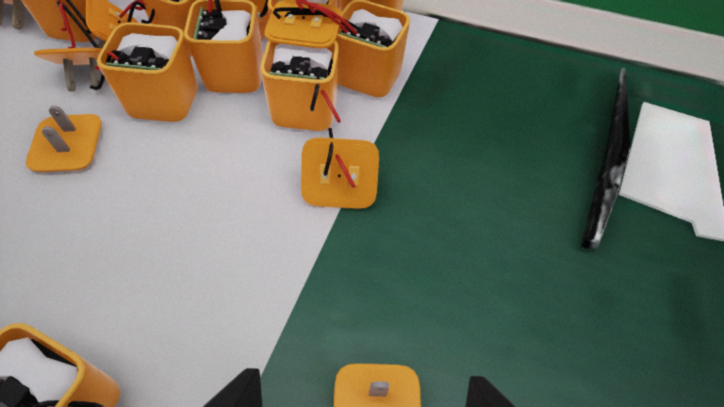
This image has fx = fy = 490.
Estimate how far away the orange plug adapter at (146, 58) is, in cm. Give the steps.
Physical size ≈ 4.5 cm
Endpoints: (140, 118), (150, 23)
Size in the image = √((150 − 140)² + (118 − 23)²) = 96 px
Depth = focal length × physical size / size in the image = 490 × 4.5 / 96 = 23.0 cm
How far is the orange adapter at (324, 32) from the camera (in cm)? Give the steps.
Physical size ≈ 6.9 cm
Endpoints: (270, 14), (403, 59)
Size in the image = √((403 − 270)² + (59 − 14)²) = 140 px
Depth = focal length × physical size / size in the image = 490 × 6.9 / 140 = 24.1 cm
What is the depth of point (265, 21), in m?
0.277
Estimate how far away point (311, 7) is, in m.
0.227
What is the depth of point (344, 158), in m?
0.212
